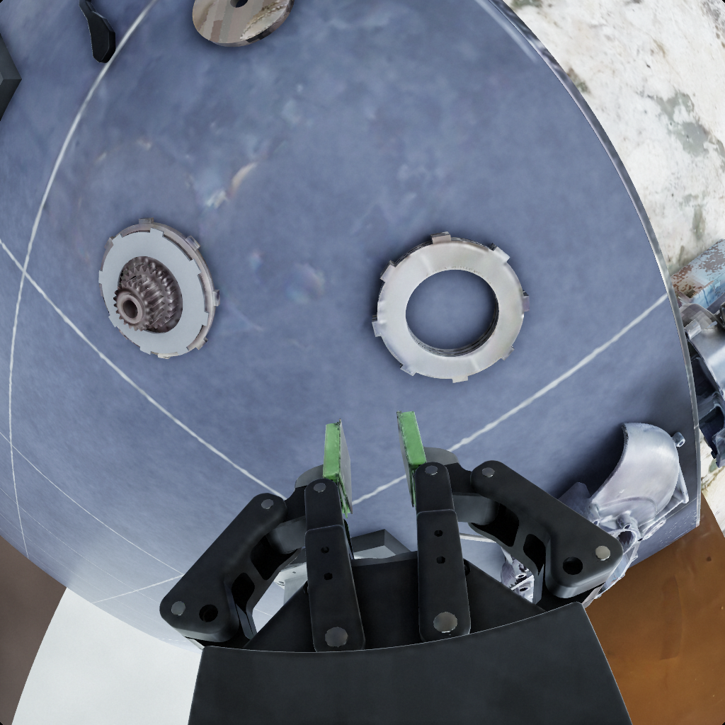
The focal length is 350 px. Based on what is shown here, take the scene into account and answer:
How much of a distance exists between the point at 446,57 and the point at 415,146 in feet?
0.20

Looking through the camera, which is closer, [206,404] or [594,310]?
[594,310]

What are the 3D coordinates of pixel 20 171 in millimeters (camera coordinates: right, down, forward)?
(-309, -172, 174)

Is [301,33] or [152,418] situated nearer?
[301,33]

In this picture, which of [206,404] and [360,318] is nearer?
[360,318]

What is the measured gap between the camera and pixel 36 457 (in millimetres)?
398

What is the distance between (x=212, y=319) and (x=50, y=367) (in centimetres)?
24.8

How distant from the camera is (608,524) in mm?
277

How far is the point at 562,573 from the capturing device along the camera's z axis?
0.226ft

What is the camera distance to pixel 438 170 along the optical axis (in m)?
0.18

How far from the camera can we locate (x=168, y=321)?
0.796ft

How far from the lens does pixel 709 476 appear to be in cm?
55.7

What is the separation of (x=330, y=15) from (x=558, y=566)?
0.27 meters

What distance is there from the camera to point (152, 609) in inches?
32.49

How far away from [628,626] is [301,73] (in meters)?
0.88

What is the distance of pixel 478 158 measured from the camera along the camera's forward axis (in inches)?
6.95

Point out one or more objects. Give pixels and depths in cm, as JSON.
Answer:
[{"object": "single grey clutch ring", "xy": [109, 278], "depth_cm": 22.2}, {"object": "clutch plate", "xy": [403, 343], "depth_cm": 23.3}, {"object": "black handled wire brush", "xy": [103, 59], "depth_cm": 13.0}]

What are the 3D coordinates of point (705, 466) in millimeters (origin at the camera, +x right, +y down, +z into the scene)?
(863, 261, 556)
